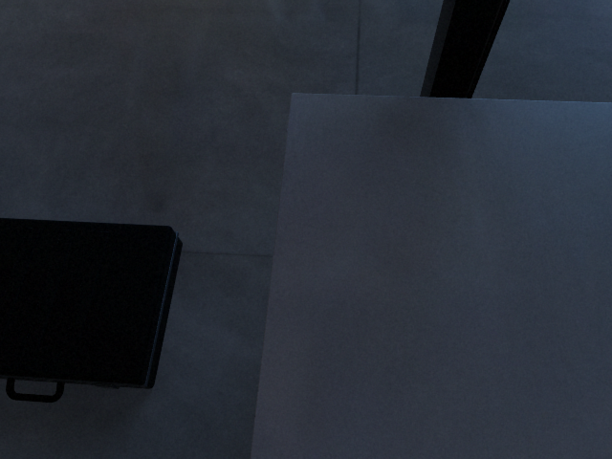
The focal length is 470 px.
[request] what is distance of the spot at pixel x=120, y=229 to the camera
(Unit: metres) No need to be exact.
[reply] 1.21
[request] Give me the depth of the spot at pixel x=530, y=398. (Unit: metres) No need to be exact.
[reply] 0.41
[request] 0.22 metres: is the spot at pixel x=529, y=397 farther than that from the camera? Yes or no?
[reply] Yes
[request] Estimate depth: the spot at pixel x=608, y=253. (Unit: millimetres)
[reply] 461
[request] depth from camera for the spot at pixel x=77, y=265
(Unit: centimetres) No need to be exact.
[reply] 117
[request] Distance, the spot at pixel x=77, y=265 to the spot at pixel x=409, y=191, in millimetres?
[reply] 955
